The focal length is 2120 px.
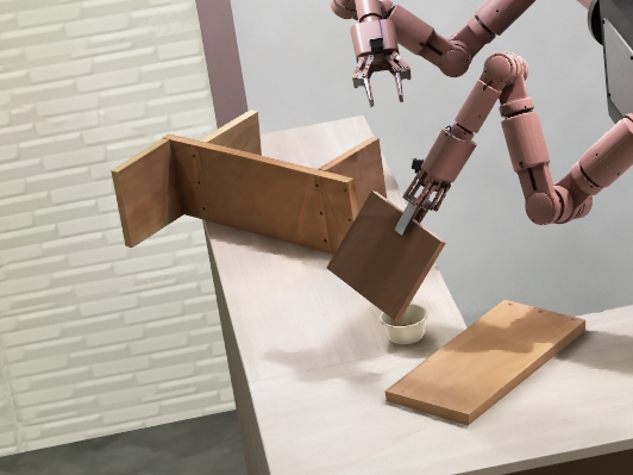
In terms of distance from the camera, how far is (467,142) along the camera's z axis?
12.302ft

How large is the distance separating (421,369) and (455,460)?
0.28 metres

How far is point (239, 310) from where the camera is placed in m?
4.13

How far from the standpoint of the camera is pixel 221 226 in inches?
176.21

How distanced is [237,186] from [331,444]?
897 millimetres

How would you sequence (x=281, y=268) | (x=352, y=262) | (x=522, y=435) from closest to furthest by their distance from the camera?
(x=522, y=435) < (x=352, y=262) < (x=281, y=268)

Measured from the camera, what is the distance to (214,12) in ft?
18.05

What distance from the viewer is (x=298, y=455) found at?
11.921 ft

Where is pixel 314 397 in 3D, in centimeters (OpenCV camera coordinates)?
(-0.3, 28.5, 380.0)

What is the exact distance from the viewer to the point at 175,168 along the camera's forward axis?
450.3 cm

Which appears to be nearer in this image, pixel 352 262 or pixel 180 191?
pixel 352 262

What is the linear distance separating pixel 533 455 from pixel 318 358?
21.49 inches

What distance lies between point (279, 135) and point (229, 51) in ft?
2.45

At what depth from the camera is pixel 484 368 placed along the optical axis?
12.351ft

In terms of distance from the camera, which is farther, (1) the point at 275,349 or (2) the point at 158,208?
(2) the point at 158,208

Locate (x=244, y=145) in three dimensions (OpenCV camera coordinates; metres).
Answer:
(-0.154, -0.196, 4.540)

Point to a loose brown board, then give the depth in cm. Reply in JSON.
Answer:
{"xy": [464, 362], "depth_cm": 379.4}

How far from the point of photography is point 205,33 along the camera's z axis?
552.2cm

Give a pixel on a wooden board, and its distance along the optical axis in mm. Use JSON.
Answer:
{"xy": [403, 267], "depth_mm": 3788}
